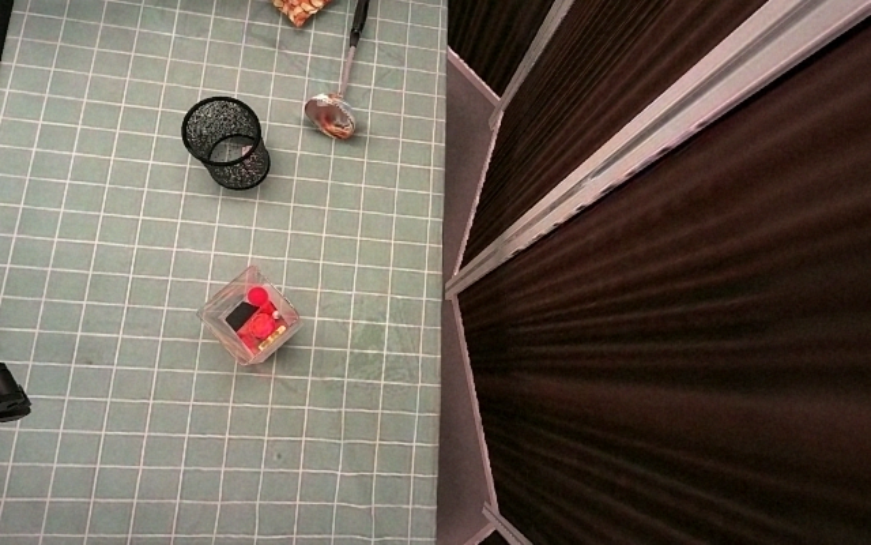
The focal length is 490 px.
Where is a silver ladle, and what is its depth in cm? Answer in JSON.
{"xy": [324, 111], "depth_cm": 70.3}
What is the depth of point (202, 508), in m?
0.60
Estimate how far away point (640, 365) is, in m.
0.55
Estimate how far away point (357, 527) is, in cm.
62.5
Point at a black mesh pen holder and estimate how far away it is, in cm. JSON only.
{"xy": [247, 157], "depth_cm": 59.3}
